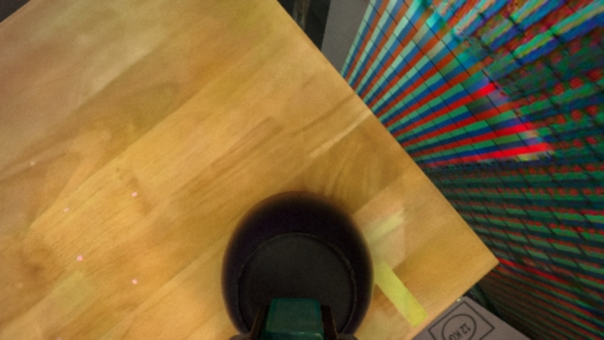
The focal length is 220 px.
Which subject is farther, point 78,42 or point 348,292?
point 78,42

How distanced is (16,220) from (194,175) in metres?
0.213

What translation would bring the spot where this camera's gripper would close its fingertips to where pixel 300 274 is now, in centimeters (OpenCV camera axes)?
(0.3, -1.5, 3.6)

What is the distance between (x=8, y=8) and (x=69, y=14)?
0.297 ft

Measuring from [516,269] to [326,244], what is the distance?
0.688 meters

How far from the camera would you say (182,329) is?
0.835 feet

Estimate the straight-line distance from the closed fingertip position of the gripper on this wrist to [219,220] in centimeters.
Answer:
14.6

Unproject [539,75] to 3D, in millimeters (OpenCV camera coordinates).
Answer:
(314, -126, 296)

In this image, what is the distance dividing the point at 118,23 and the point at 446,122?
58.2 centimetres

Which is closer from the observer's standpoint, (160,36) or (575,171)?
(160,36)

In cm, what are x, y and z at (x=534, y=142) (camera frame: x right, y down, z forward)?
(36.7, -4.4, 35.3)

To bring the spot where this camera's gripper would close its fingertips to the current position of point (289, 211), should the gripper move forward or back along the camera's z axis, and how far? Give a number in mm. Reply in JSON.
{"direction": "forward", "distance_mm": 53}

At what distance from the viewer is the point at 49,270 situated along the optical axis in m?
0.258

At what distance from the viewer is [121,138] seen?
26.7 cm

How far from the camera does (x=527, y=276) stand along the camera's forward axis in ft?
1.845

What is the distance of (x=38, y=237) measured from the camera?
260 millimetres

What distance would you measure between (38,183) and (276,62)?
0.315 m

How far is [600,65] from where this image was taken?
245 mm

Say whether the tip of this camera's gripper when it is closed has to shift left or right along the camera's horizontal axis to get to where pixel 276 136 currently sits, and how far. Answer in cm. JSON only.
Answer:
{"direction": "left", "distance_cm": 2.5}

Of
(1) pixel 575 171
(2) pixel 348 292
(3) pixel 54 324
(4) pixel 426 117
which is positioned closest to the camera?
(2) pixel 348 292

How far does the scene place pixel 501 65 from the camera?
327 millimetres

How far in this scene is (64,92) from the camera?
0.886 feet

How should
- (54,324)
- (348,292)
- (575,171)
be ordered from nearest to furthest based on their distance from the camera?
(348,292) < (54,324) < (575,171)

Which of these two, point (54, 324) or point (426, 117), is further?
point (426, 117)

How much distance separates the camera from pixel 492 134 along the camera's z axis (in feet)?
1.340

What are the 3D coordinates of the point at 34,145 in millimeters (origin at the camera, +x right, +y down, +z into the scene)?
(-318, -29, 266)

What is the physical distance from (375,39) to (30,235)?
66.5 cm
